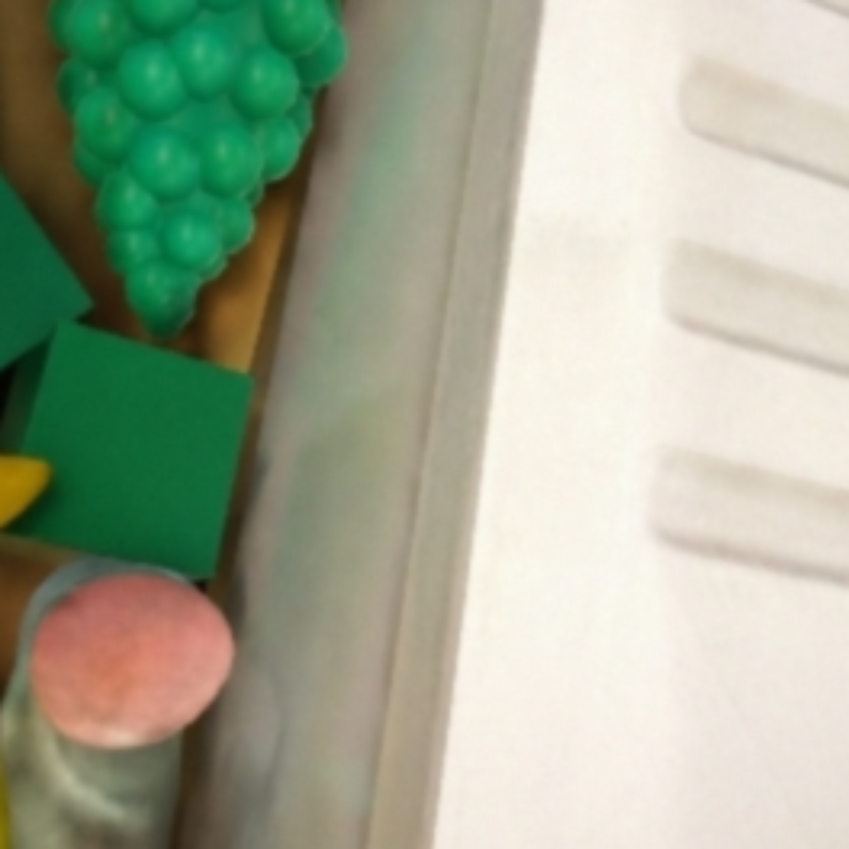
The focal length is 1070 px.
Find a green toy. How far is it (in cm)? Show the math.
Position in the image: (168, 120)
Endpoints: (58, 103), (343, 63)
Size in pixels = √((343 − 58)² + (103 − 63)²) = 288 px
Real size ≈ 4.5 cm
Distance = focal length × real size / size in pixels = 1070 × 4.5 / 288 = 16.7 cm
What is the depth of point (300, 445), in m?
0.17
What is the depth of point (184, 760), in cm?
17.4
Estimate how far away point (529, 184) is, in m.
0.09
